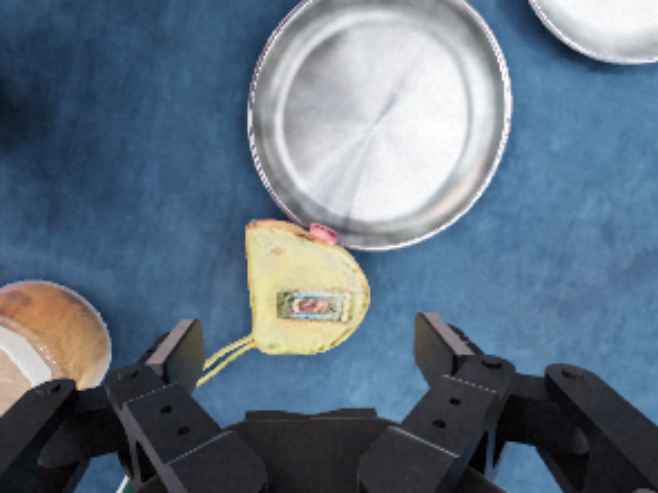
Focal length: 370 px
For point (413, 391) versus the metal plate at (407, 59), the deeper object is point (413, 391).
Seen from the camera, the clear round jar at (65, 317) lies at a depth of 0.191 meters.
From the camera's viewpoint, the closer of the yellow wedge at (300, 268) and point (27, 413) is point (27, 413).
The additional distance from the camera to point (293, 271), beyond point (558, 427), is 0.093 meters.
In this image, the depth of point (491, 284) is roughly 0.235 meters.
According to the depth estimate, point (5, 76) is 0.189 meters from the camera.
